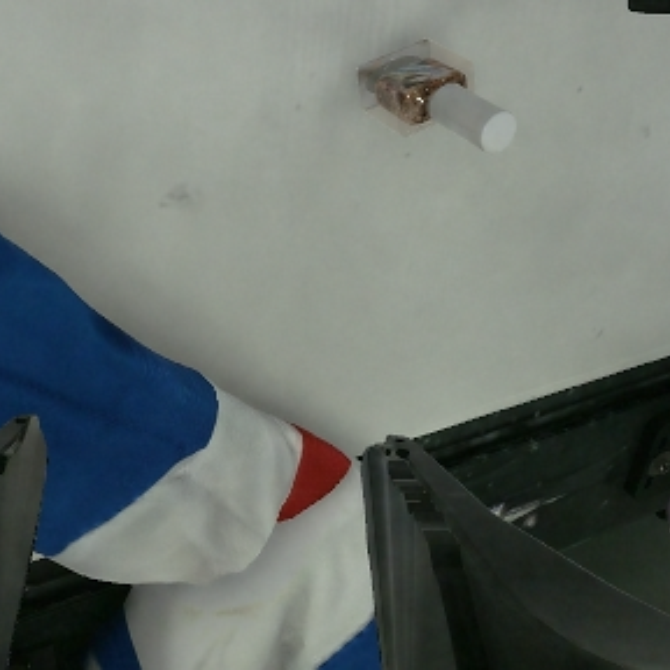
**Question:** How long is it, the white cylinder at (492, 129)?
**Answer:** 0.034 metres end to end.

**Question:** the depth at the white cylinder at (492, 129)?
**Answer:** It's roughly 0.305 metres from the lens.

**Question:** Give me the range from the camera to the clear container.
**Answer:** It's roughly 0.334 metres from the lens.

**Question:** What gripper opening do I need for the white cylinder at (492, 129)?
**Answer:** 0.015 metres wide.

